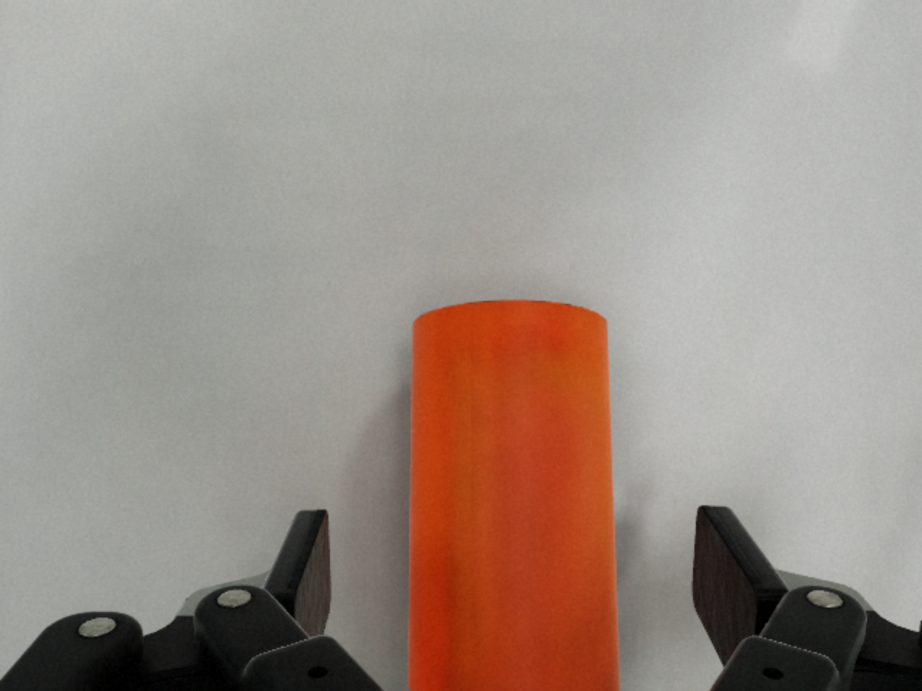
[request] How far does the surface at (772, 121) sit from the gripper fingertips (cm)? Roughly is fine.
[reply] 14 centimetres.
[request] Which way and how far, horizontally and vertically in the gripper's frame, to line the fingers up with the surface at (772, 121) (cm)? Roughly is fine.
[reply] 8 centimetres right, then 8 centimetres up.
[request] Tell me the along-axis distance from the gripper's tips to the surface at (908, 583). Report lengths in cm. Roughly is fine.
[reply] 3 centimetres.
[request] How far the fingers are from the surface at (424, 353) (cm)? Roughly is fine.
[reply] 4 centimetres.
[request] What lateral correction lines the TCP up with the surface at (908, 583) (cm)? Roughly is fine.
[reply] 10 centimetres right.
